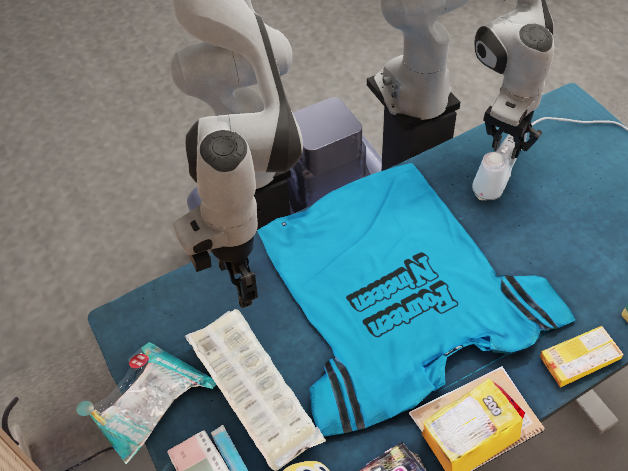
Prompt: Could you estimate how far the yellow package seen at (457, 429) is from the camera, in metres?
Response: 1.35

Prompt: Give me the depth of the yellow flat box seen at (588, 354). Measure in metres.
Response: 1.48

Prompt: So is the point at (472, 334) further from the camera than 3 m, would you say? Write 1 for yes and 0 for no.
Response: 0

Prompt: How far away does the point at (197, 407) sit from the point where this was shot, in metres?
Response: 1.48

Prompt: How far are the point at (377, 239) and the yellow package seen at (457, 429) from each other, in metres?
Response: 0.50

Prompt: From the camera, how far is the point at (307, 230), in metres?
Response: 1.72

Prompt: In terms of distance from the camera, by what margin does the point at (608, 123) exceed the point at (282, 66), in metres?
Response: 0.35

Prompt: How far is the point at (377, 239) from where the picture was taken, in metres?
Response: 1.70

